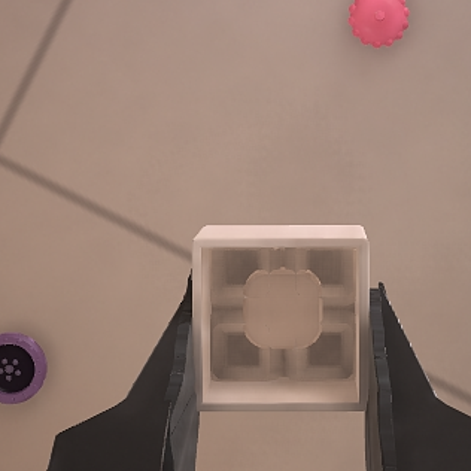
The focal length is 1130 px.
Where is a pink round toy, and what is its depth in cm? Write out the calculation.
Position in the image: (385, 14)
Edge pixels: (350, 13), (406, 19)
Size in the image = √((406 − 350)² + (19 − 13)²) = 56 px
True size ≈ 2.4 cm
Distance = focal length × true size ÷ size in the image = 1130 × 2.4 ÷ 56 = 48.4 cm
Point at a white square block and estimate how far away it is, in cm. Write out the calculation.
Position in the image: (252, 304)
Edge pixels: (280, 225), (280, 411)
Size in the image = 411 − 225 = 186 px
True size ≈ 2.3 cm
Distance = focal length × true size ÷ size in the image = 1130 × 2.3 ÷ 186 = 14.0 cm
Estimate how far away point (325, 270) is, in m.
0.146
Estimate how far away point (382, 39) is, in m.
0.489
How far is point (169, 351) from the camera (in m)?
0.128
